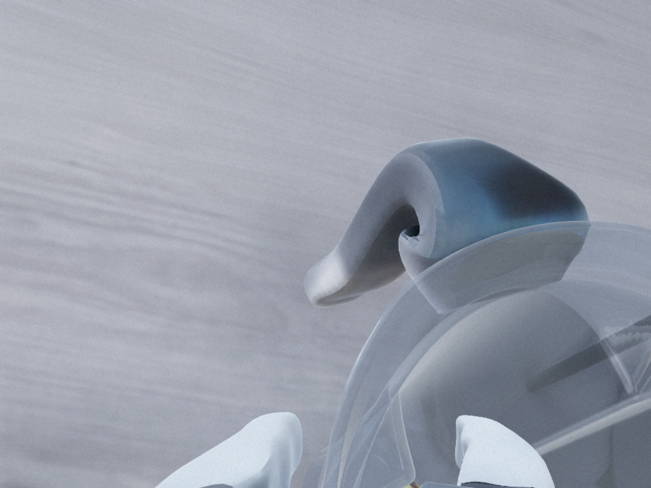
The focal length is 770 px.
### Under 200 mm from my fingertips to the spot at [267, 154]?
no

### How far forward, along the gripper's axis, is the spot at [637, 136] from the tips of the jaws? Reply in plain English.
Close to 390 mm.

### Should the jaws be shifted right to match up with the spot at [637, 136]?
yes

### In which lateral direction, left or right, does the spot at [114, 307] sit relative to the gripper? Reply in plain English.
Left.

### How far is the spot at [114, 307] beyond where the jaws currently end, along the gripper axis? Reply in plain English.
About 196 mm.

